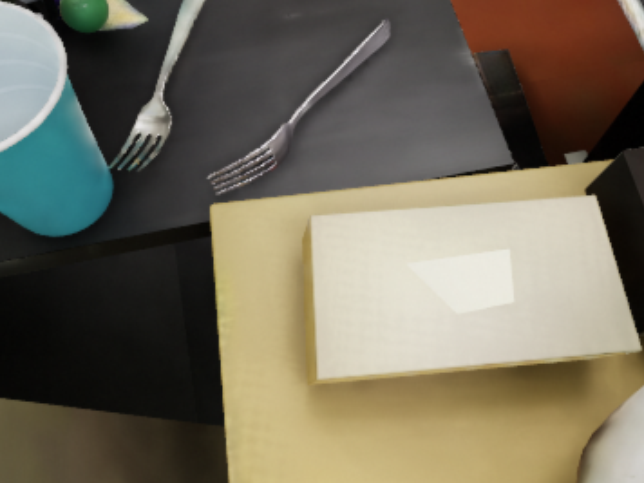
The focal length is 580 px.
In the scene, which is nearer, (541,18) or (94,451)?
(94,451)

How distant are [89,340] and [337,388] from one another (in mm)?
914

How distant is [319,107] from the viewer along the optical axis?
1.380 ft

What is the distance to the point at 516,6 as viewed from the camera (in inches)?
56.03

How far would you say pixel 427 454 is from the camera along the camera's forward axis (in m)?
0.301

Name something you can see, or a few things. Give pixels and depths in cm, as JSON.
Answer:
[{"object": "beige box", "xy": [554, 279], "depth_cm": 28.9}, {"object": "silver fork", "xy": [154, 120], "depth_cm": 41.5}]

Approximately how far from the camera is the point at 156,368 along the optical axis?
108.7 cm

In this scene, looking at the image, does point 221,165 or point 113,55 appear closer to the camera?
point 221,165

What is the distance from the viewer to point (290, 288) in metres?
0.339

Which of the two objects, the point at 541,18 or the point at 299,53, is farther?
the point at 541,18

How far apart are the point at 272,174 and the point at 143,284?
826mm

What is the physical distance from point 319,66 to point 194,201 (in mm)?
140

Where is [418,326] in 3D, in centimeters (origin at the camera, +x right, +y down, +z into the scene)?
(4.8, 4.2, 28.1)

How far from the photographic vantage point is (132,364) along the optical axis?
1091 millimetres

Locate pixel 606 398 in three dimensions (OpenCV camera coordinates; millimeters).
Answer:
(157, 87, 310)

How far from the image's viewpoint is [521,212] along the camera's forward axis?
0.305 m

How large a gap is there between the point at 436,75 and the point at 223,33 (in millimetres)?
164

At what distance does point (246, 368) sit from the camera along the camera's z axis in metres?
0.321
